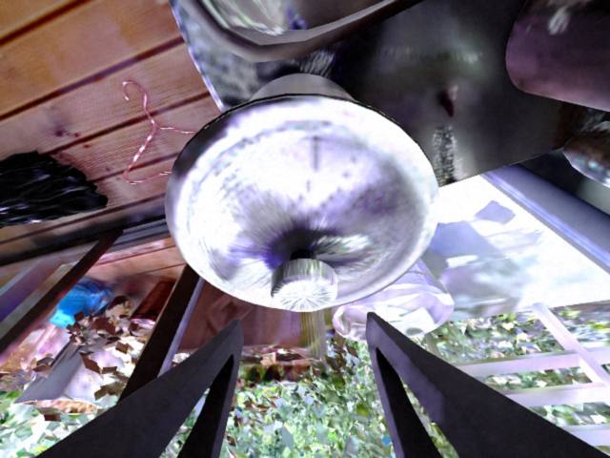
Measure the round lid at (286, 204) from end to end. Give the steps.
Physical span ~ 17.0 cm
Endpoints: (165, 204), (440, 204)
Span in pixels = 440 - 165 = 275 px
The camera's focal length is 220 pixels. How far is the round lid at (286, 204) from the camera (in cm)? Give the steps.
Distance = focal length * physical span / span in pixels = 220 * 17.0 / 275 = 13.6 cm
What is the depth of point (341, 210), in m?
0.127
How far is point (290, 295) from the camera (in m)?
0.126
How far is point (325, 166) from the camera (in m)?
0.115
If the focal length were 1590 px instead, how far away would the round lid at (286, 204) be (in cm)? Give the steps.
Distance = focal length * physical span / span in pixels = 1590 * 17.0 / 275 = 98.3 cm
